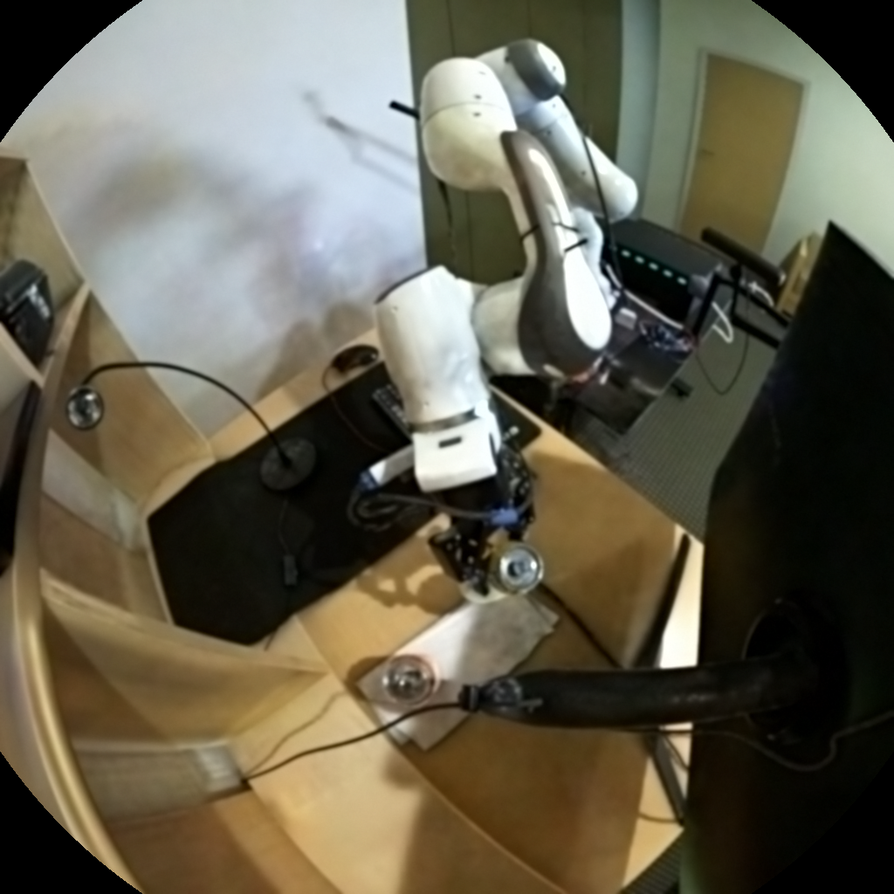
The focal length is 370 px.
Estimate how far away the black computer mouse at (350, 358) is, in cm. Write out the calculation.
Actual span ≈ 12.0 cm
Edge pixels: (331, 364), (378, 350)
Apparent span = sqrt((378 - 331)^2 + (364 - 350)^2) = 49 px
Depth = focal length * actual span / apparent span = 370 * 12.0 / 49 = 90.6 cm
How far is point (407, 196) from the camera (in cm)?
110.4
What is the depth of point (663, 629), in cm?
45.9
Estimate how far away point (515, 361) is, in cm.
33.1
